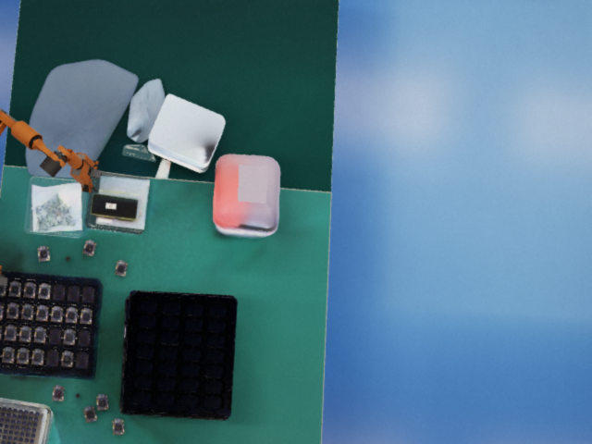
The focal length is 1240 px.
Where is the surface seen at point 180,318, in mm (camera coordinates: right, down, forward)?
(-386, 324, 4146)

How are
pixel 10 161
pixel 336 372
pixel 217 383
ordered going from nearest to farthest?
pixel 217 383, pixel 10 161, pixel 336 372

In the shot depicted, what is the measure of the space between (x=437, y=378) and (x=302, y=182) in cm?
122.2

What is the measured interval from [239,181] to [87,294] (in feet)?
2.214

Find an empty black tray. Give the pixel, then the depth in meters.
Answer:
(173, 355), 4.121 meters

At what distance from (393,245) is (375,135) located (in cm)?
50.2

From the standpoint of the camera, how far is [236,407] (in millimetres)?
4393

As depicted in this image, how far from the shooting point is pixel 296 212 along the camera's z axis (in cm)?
458.0

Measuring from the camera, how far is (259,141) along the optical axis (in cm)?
461.7

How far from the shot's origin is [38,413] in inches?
159.96

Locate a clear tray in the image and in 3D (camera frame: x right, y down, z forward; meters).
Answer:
(77, 201), at (-0.788, -0.075, 4.458)

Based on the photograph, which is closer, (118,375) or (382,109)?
(118,375)

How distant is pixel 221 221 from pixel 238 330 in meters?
0.415

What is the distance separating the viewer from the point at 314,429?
441.7 centimetres

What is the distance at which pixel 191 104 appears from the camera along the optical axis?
14.671 feet

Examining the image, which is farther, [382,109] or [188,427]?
[382,109]

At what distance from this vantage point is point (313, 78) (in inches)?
185.14

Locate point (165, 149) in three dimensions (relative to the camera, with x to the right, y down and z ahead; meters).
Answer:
(-0.468, -0.260, 4.429)

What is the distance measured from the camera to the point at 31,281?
436.9 centimetres
